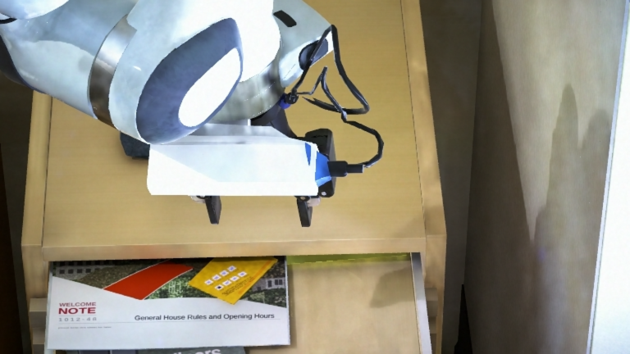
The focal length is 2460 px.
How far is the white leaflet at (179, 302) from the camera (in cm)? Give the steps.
Actual size ≈ 21.7 cm
Endpoints: (50, 306), (287, 300)
Apparent size = √((287 − 50)² + (306 − 300)²) = 237 px
Distance from the camera = focal length × actual size ÷ apparent size = 2460 × 21.7 ÷ 237 = 225.2 cm
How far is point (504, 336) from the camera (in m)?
2.68
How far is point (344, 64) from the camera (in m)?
2.48
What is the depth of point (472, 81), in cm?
291.0
